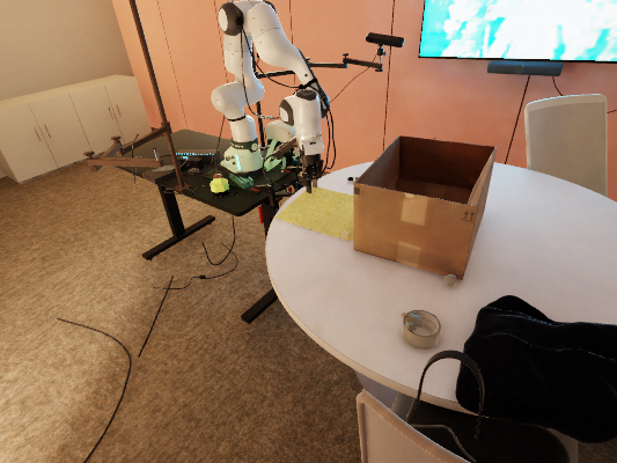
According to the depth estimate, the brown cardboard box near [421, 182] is 1.52m from the camera.
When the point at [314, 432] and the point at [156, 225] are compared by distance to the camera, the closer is the point at [314, 432].
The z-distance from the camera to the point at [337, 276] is 1.19m.
